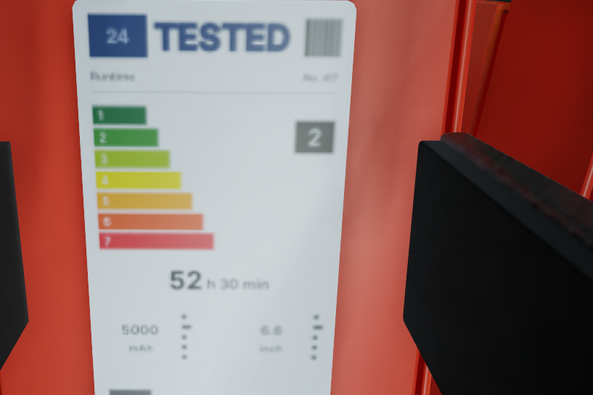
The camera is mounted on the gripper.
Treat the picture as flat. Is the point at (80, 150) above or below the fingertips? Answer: Above
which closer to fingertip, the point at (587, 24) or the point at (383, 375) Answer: The point at (383, 375)
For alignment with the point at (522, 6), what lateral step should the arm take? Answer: Right 7.1 centimeters
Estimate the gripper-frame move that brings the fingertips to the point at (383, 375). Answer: Right 3.3 centimeters, down 4.1 centimeters, forward 2.6 centimeters
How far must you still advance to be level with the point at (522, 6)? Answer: 7.0 centimeters
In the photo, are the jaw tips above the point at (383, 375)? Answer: Yes
